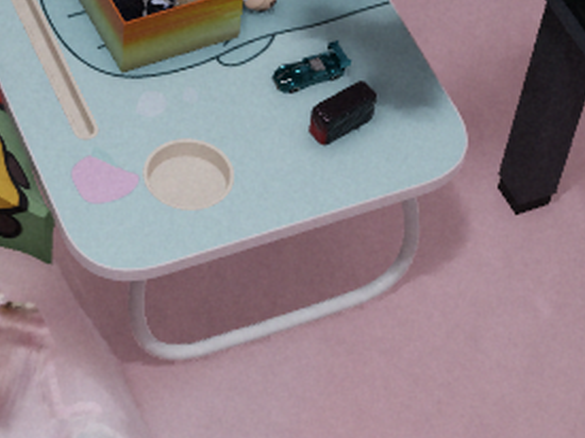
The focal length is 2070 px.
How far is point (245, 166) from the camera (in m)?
1.910
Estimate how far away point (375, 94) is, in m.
1.921
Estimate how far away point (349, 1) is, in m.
2.045
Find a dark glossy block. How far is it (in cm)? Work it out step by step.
Position in the image: (339, 115)
Opposite edges: (308, 132), (376, 94)
Apparent size = √((376 - 308)² + (132 - 94)²) = 78 px
Real size ≈ 7.2 cm
Distance from the camera = focal length × real size / apparent size = 2070 × 7.2 / 78 = 191.1 cm
